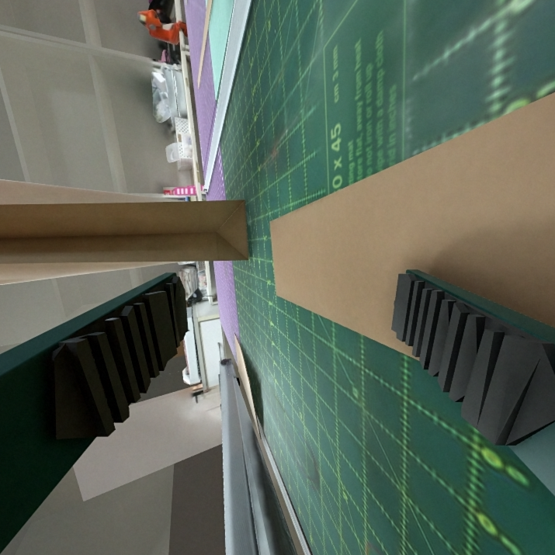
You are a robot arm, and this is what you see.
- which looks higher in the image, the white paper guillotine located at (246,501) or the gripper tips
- the gripper tips
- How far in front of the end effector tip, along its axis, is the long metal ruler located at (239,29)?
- approximately 21.6 centimetres
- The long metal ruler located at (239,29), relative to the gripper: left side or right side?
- left
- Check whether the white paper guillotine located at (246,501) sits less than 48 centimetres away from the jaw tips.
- yes
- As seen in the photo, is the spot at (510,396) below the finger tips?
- yes
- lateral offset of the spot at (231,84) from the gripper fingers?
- 7.5 centimetres to the left
